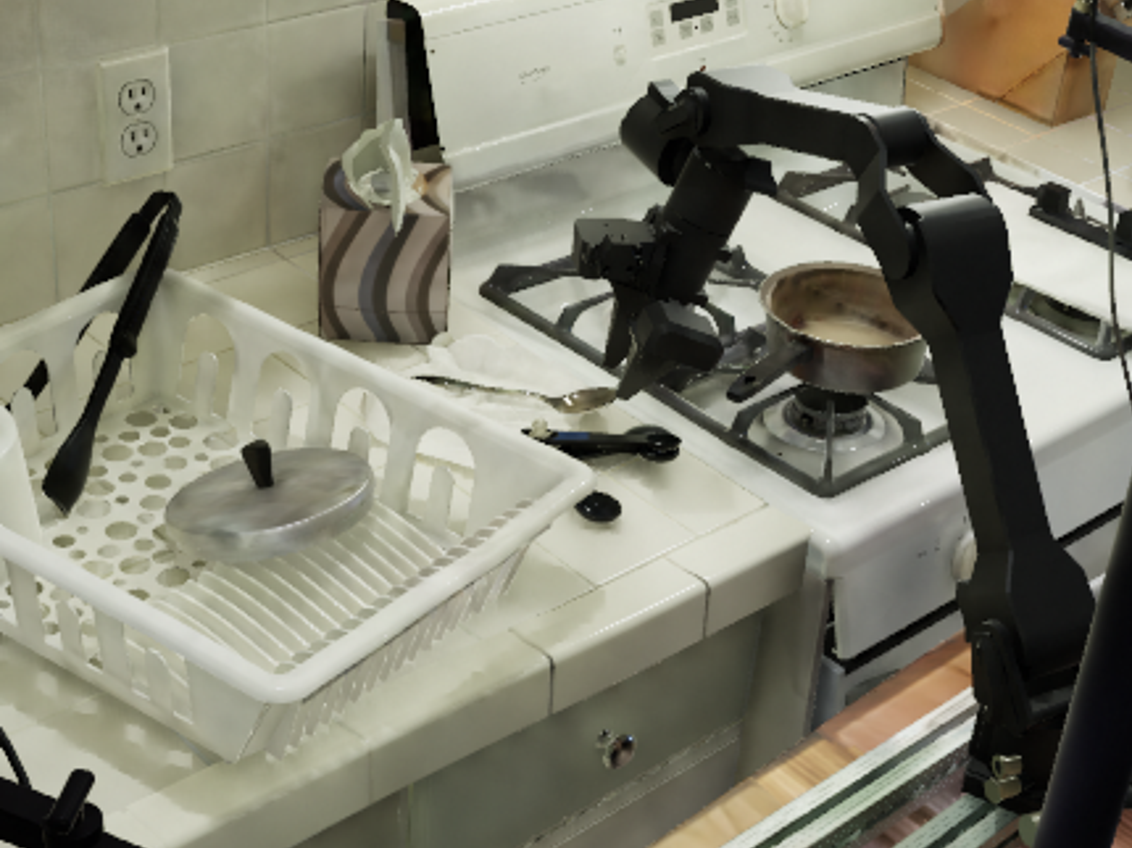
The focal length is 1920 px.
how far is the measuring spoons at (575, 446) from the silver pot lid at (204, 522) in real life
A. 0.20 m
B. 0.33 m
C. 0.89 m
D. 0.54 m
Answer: B
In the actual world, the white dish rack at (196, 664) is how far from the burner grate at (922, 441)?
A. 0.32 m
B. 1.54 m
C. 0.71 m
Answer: C
